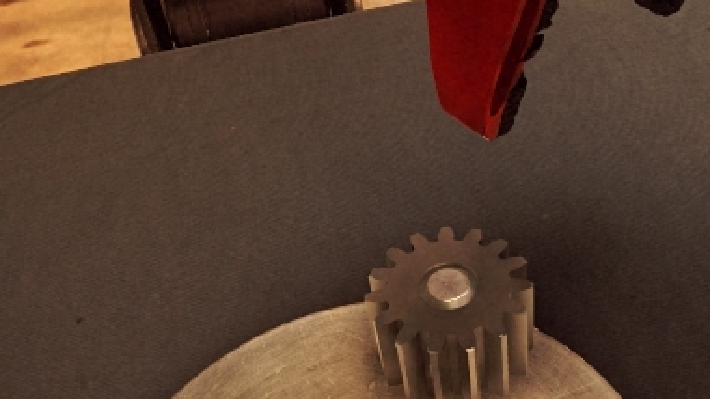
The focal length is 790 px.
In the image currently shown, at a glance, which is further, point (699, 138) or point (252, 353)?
point (699, 138)

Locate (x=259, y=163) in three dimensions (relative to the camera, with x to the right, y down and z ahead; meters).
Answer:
(-0.034, -0.013, 0.300)

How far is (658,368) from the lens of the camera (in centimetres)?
20.6

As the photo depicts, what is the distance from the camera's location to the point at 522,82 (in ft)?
0.462

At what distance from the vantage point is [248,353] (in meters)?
0.224

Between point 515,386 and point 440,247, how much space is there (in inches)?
1.62

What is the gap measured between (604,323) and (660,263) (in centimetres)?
3.0

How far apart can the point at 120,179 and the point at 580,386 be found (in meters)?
0.187

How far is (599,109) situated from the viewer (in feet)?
0.967

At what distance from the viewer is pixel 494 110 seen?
0.476 ft

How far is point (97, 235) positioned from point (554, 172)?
0.519 feet

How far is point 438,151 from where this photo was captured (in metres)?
0.290

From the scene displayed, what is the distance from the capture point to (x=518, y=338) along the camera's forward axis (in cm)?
19.2

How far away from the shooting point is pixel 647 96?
0.297 m

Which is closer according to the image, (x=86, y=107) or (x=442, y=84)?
(x=442, y=84)

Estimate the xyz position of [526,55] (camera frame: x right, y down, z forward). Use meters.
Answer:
(0.030, -0.025, 0.135)

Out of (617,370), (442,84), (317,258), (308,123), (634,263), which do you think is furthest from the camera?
(308,123)

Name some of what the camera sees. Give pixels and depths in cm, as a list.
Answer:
- planetary gear (405, 325): 18.9 cm
